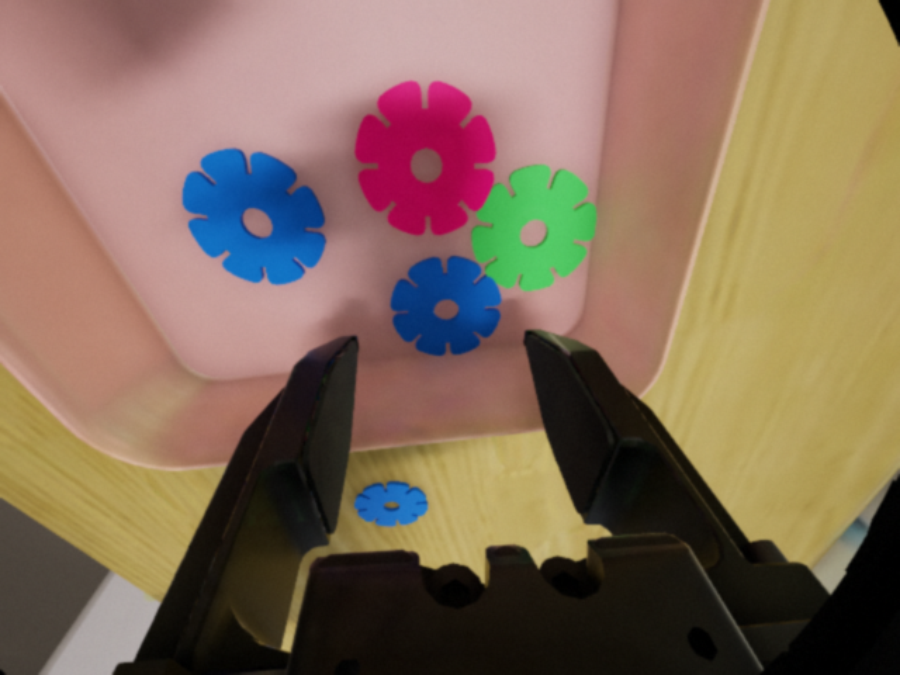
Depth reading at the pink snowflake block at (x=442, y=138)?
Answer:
100 mm
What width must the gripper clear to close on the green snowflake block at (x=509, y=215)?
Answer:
40 mm
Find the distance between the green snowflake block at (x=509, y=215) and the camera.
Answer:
113 mm
